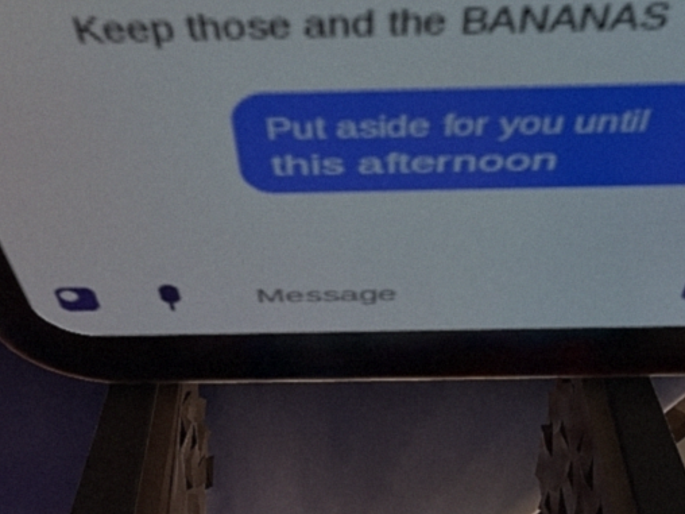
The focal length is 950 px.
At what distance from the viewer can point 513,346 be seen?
0.285 feet

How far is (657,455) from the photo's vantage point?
85mm

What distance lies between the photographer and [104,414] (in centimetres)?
8.8

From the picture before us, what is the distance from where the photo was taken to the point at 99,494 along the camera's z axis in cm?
8.2

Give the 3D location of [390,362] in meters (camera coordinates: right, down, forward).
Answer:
(0.004, 0.010, 0.088)

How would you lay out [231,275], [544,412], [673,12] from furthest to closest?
[544,412]
[231,275]
[673,12]

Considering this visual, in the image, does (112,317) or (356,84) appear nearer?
(356,84)

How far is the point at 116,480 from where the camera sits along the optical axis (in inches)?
3.28

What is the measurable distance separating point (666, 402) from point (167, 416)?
0.211 feet

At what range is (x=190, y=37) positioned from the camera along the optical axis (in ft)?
0.190

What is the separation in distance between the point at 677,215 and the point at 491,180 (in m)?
0.015

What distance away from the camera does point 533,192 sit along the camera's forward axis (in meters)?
0.070

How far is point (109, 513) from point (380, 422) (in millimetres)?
47

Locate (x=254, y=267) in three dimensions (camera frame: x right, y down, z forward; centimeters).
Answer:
(-0.7, 0.1, 7.7)

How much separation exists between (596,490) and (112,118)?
54 mm

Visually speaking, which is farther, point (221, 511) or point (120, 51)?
point (221, 511)

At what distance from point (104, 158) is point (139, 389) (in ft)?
0.101

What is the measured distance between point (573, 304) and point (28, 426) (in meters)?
0.075

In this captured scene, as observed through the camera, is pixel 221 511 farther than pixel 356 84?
Yes

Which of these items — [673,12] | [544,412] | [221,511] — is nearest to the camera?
[673,12]

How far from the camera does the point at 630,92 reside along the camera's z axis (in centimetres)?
6.2

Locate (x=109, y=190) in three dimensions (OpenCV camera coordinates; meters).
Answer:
(-0.017, -0.005, 0.069)

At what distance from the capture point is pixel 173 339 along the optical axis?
8.6 cm
